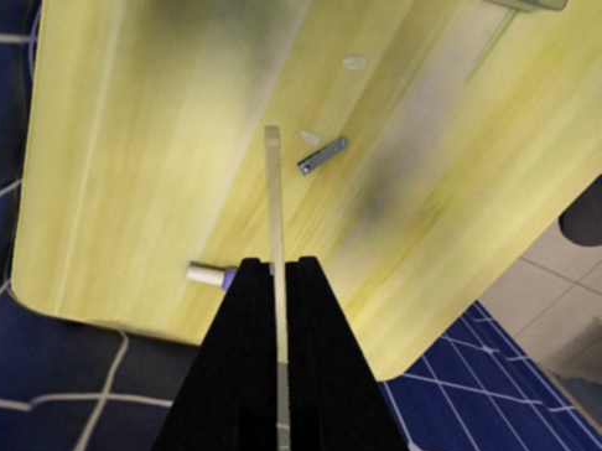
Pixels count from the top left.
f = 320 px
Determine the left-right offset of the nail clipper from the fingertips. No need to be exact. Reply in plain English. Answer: Best guess: 0.03 m to the right.
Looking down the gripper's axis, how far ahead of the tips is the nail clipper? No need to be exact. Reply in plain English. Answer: 0.27 m more.
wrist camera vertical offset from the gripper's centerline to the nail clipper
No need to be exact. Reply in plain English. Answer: Approximately 0.01 m up.
